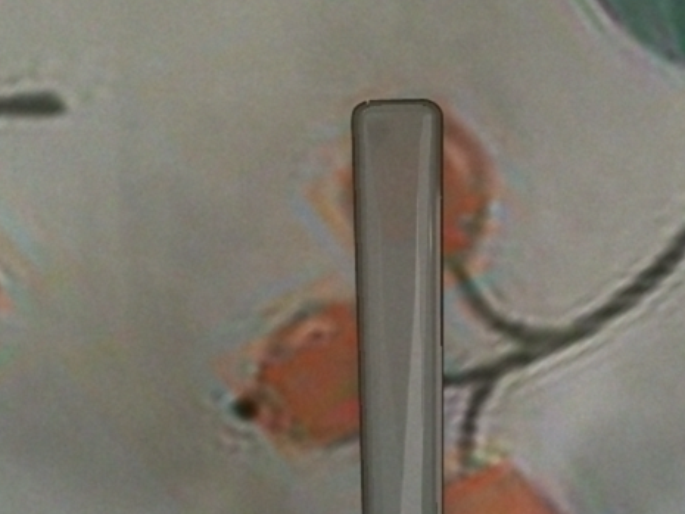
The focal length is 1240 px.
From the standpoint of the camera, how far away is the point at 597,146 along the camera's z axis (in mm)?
162

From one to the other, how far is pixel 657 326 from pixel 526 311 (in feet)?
0.058

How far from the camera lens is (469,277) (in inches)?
6.47

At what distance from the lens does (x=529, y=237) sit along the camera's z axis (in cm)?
16.3

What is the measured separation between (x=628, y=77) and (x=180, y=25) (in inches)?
2.31

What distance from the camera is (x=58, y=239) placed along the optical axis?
6.55 inches

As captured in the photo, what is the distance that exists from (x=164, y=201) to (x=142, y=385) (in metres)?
0.025

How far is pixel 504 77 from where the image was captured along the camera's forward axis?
0.530 feet

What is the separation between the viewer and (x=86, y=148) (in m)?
0.165

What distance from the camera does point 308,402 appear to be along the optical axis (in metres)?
0.167

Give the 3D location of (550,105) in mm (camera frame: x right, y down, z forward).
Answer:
(27, -20, 162)

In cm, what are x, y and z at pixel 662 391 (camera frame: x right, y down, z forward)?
(4.3, 1.8, 16.5)

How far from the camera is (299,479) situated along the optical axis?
0.552 ft

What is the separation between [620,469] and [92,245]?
0.254 feet

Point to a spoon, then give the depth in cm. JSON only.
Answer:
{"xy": [389, 249], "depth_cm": 16.1}
